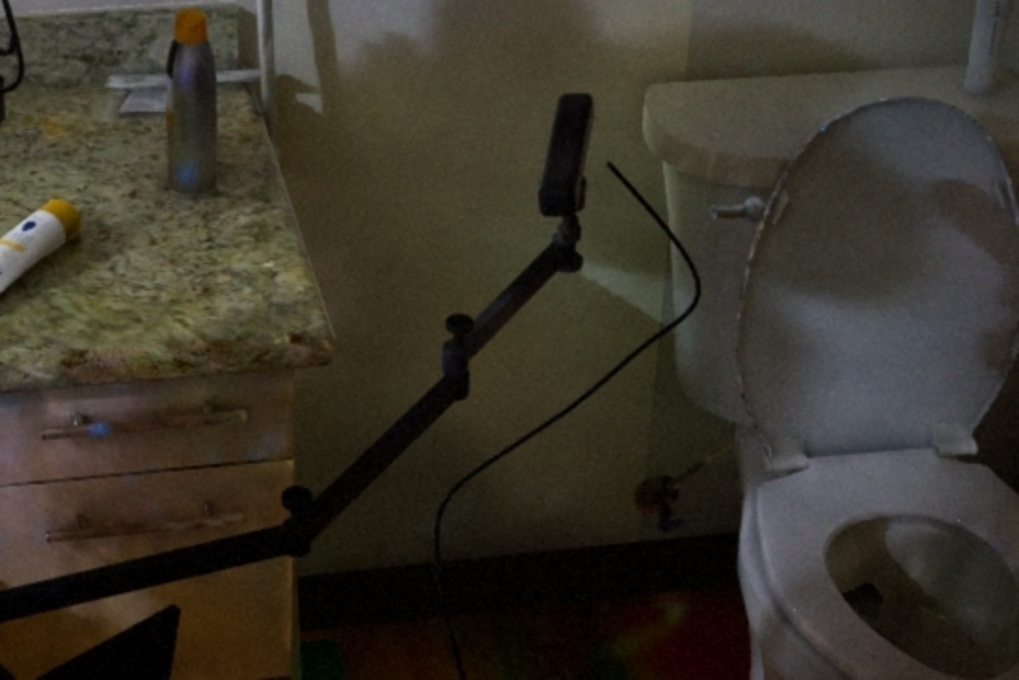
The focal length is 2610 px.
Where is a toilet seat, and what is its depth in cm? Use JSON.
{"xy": [792, 513], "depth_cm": 295.7}
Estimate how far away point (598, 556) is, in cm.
344.4
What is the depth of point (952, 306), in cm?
300.0
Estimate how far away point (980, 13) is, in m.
2.997
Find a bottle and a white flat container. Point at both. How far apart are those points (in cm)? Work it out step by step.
Bottle: pixel (192, 86), depth ~ 262.6 cm
White flat container: pixel (4, 252), depth ~ 254.9 cm
Offset in the image plane ~ 24.4 cm
Depth offset = 262.6 - 254.9 = 7.7 cm
Distance = sqrt(offset in the image plane**2 + depth offset**2) = sqrt(24.4**2 + 7.7**2) = 25.6 cm
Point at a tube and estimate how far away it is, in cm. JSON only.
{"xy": [982, 49], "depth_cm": 301.3}
